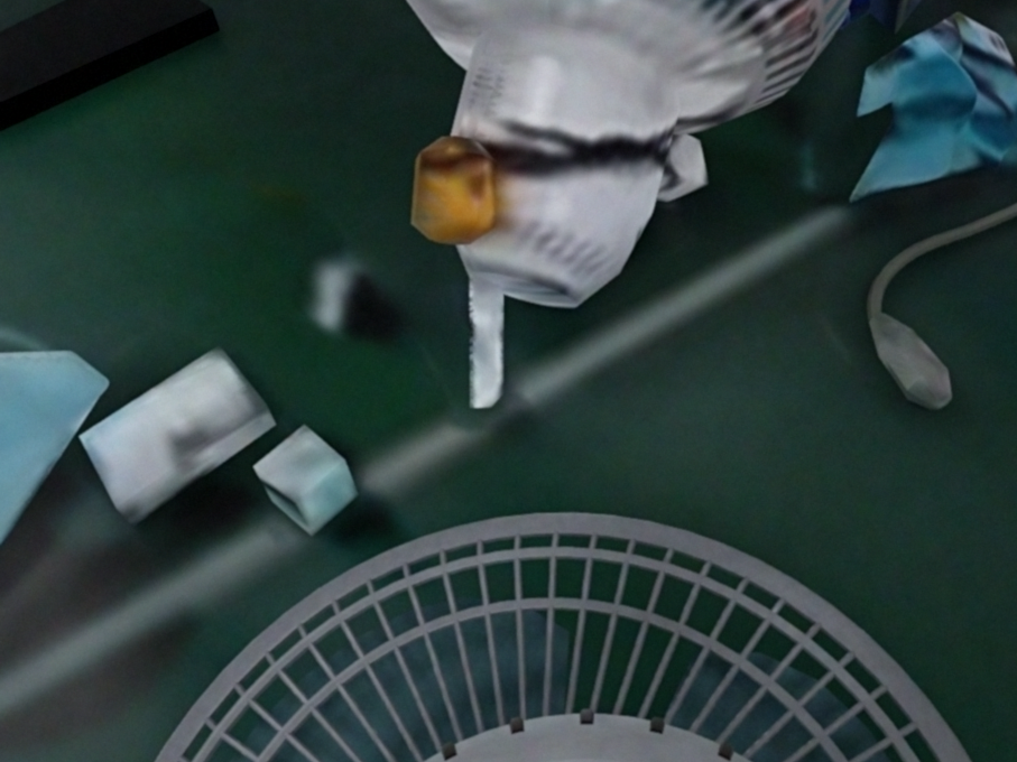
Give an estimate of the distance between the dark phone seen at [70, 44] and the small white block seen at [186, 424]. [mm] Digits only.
335
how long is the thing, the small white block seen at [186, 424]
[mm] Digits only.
69
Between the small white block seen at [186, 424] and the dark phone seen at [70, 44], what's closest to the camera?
small white block
